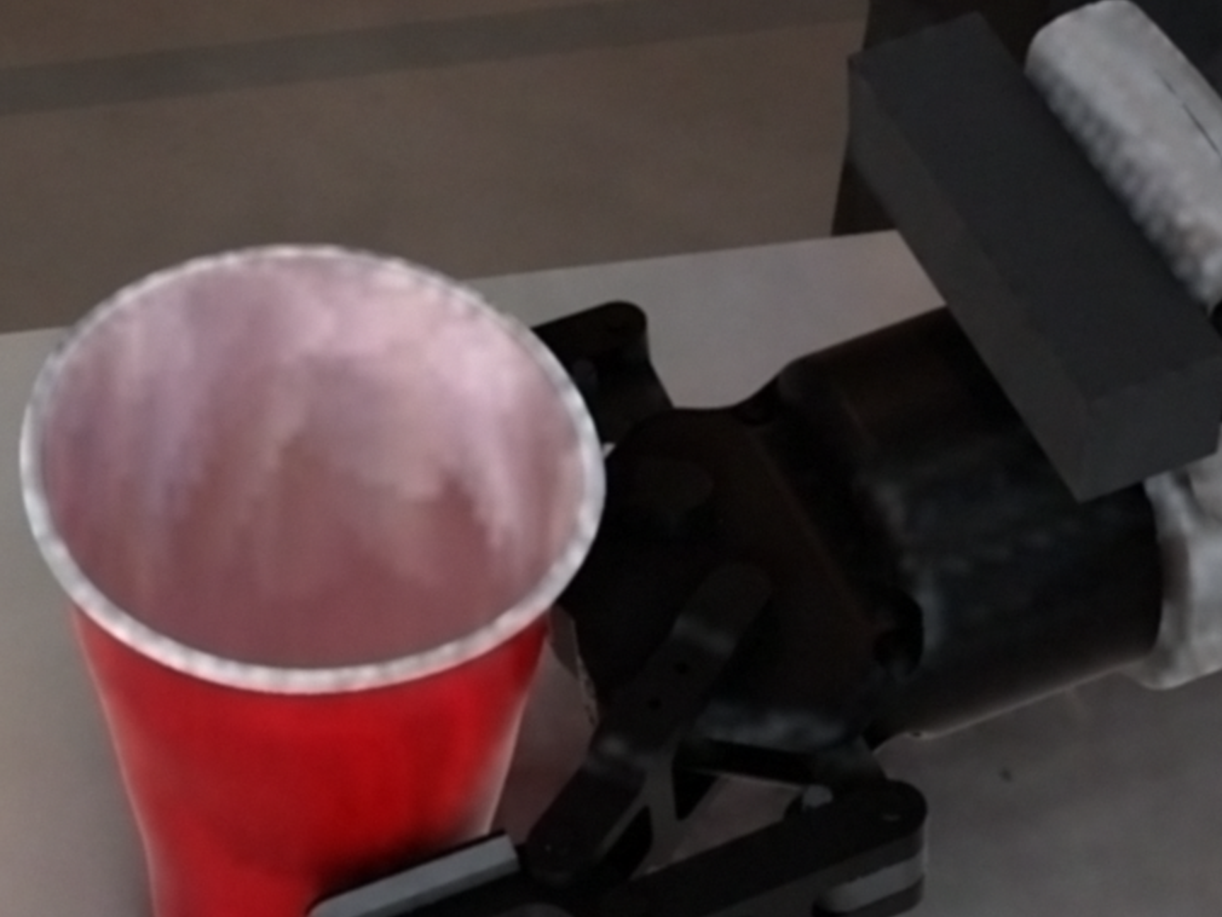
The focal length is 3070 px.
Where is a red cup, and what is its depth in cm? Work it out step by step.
Location: (273, 420)
Opposite edges: (153, 909), (388, 254)
Apparent size = √((388 - 153)² + (909 - 254)²) = 696 px
Real size ≈ 12.9 cm
Depth = focal length × real size / apparent size = 3070 × 12.9 / 696 = 56.9 cm
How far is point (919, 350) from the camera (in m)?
0.551
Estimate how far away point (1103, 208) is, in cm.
50.9
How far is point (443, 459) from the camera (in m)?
0.550
